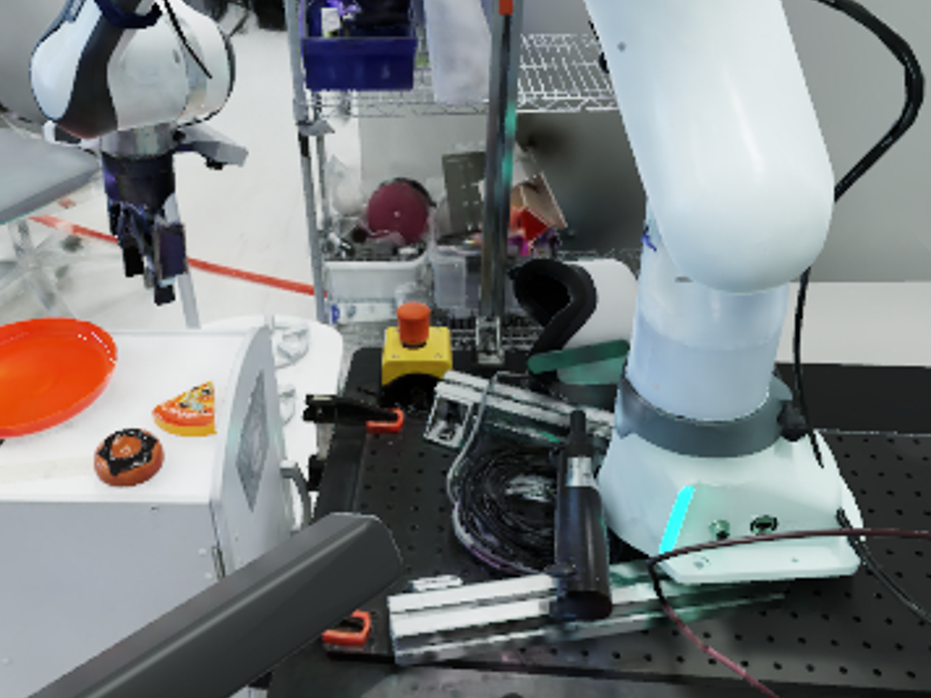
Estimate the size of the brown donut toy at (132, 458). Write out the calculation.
Actual size: about 5.9 cm
Opposite edges: (94, 458), (164, 458)
Size in pixels = 164 - 94 = 70 px
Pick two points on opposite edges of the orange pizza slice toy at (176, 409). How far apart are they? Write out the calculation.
Actual size: about 5.5 cm
Opposite edges: (154, 409), (213, 409)
Size in pixels = 213 - 154 = 59 px
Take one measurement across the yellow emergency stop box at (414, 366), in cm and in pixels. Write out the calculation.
Actual size: about 11.1 cm
Opposite edges: (414, 303), (414, 402)
Size in pixels = 402 - 303 = 99 px
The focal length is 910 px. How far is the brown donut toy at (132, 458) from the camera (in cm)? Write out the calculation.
Depth = focal length * actual size / size in pixels = 910 * 5.9 / 70 = 76.7 cm
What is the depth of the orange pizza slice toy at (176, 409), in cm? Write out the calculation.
Depth = focal length * actual size / size in pixels = 910 * 5.5 / 59 = 84.8 cm
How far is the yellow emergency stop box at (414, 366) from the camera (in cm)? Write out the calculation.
Depth = focal length * actual size / size in pixels = 910 * 11.1 / 99 = 102.0 cm
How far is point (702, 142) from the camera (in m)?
0.545
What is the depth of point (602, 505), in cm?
80.1
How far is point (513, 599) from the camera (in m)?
0.761
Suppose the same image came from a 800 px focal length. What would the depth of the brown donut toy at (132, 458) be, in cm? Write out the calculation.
Depth = focal length * actual size / size in pixels = 800 * 5.9 / 70 = 67.4 cm
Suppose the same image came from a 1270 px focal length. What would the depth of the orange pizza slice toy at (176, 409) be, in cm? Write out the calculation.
Depth = focal length * actual size / size in pixels = 1270 * 5.5 / 59 = 118.4 cm
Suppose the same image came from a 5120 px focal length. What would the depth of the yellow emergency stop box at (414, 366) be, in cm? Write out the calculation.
Depth = focal length * actual size / size in pixels = 5120 * 11.1 / 99 = 574.1 cm
